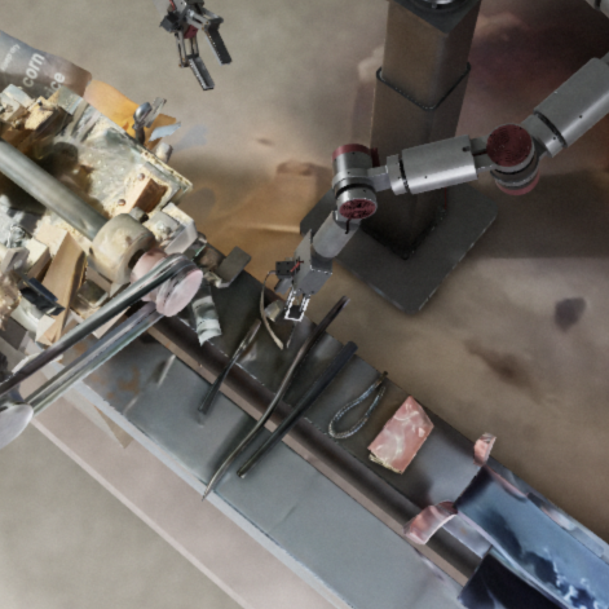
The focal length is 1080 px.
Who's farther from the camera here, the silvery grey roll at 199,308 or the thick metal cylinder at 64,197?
Of the silvery grey roll at 199,308 and the thick metal cylinder at 64,197, the more distant from the viewpoint is the silvery grey roll.
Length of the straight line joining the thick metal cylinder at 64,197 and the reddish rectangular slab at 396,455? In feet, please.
Measured in 3D, the distance from the thick metal cylinder at 64,197 to the reddish rectangular slab at 396,455 is 2.4 feet.
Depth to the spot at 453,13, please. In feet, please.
The image puts the spot at 453,13 at a depth of 6.8 feet.
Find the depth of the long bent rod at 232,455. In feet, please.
The camera depth at the long bent rod at 232,455 is 6.3 feet.
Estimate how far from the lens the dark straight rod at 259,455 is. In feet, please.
The dark straight rod at 259,455 lies at roughly 6.3 feet from the camera.
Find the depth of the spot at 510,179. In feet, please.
From the viewpoint of this photo, the spot at 510,179 is 5.6 feet away.
